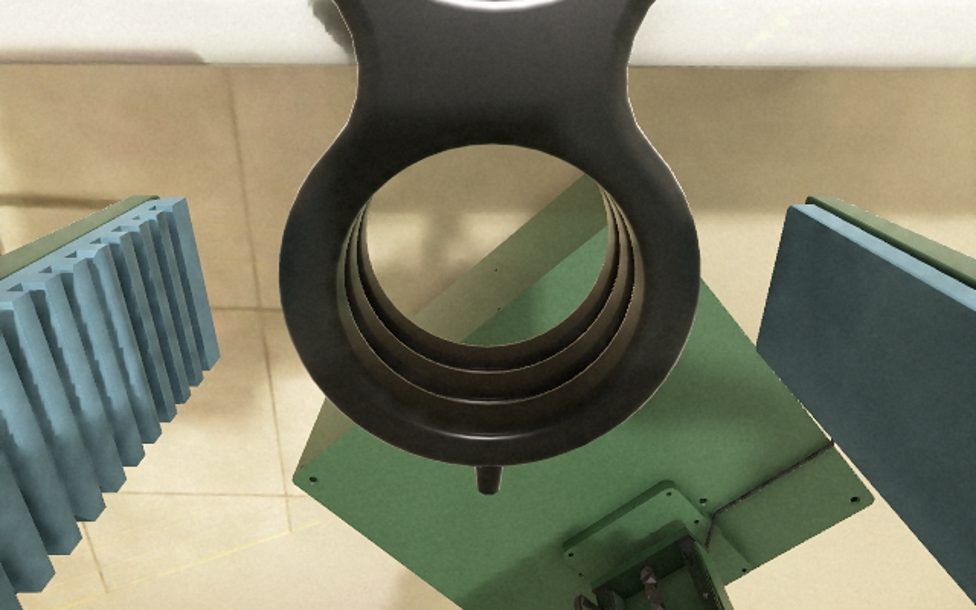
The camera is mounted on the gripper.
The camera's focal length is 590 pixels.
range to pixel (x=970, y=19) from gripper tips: 8.8 centimeters.
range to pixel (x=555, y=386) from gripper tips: 2.6 centimeters.
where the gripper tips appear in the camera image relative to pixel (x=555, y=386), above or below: Above.
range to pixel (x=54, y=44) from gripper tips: 8.0 centimeters.
